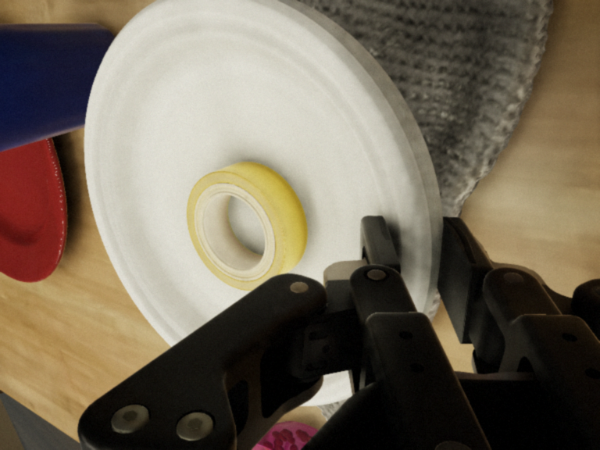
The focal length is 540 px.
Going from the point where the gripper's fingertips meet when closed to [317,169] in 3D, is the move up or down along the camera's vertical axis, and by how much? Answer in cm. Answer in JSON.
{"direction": "up", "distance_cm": 2.5}

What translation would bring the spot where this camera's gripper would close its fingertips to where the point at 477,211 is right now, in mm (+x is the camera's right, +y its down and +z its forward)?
(53, -13, 95)

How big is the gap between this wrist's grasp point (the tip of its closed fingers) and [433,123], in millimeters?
98

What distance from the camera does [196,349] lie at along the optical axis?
0.10 meters

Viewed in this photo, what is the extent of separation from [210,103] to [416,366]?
0.14m

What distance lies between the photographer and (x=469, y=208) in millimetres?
265

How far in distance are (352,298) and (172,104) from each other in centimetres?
12.2

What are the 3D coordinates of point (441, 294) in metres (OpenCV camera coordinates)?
(0.042, 0.021, 0.162)

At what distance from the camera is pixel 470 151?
9.13 inches

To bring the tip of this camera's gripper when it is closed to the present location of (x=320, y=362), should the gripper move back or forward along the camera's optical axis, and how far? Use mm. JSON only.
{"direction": "back", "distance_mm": 50}

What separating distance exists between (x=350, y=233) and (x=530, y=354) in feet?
0.30

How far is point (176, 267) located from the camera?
236 mm

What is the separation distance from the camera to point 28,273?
52.7cm

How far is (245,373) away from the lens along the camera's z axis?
0.10 m

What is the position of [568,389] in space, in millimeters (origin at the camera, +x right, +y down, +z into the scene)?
(41, 25, 82)

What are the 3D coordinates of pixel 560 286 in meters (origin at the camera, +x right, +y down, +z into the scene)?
(0.122, 0.029, 0.252)

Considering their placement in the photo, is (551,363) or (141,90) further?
(141,90)

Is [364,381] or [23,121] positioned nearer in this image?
[364,381]

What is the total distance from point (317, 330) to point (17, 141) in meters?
0.29

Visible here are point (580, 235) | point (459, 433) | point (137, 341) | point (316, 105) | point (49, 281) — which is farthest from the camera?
point (49, 281)

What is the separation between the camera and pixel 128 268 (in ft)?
0.78

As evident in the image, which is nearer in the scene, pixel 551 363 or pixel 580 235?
pixel 551 363

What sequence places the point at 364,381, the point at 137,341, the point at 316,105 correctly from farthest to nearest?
the point at 137,341 → the point at 316,105 → the point at 364,381

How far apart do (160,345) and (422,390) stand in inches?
16.82

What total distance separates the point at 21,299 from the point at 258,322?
601 mm

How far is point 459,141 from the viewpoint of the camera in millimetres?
234

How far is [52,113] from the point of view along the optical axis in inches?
13.07
